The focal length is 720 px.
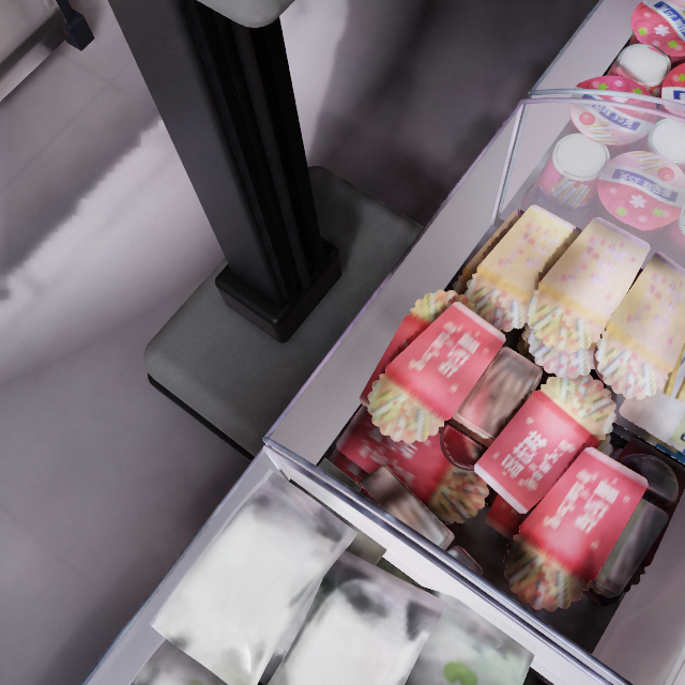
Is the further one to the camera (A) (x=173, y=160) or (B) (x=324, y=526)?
(A) (x=173, y=160)

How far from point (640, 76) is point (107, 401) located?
3.461 feet

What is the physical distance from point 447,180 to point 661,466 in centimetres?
104.2

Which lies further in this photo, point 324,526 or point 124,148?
point 124,148

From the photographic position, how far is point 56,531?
1251mm

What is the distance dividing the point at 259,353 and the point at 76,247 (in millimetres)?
565

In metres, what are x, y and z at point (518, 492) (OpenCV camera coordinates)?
(0.122, 0.104, 0.497)

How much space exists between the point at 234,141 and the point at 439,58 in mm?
1015

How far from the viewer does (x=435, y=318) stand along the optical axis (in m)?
0.54

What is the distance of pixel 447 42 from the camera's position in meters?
1.59

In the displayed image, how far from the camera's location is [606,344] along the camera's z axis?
0.51 metres

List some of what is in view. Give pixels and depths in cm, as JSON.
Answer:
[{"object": "yellow snack container", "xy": [629, 362], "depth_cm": 50.6}, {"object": "red snack container", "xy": [572, 518], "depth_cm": 48.0}, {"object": "white packet", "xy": [229, 600], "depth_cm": 42.2}]

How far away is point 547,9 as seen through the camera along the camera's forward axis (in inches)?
63.10

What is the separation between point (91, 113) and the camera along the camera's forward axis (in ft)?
5.19

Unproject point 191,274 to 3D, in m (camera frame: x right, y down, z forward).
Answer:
(-0.298, -0.134, 1.418)

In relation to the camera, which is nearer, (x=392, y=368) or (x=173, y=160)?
(x=392, y=368)

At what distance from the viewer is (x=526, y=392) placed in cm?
53.2

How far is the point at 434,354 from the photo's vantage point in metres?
0.51
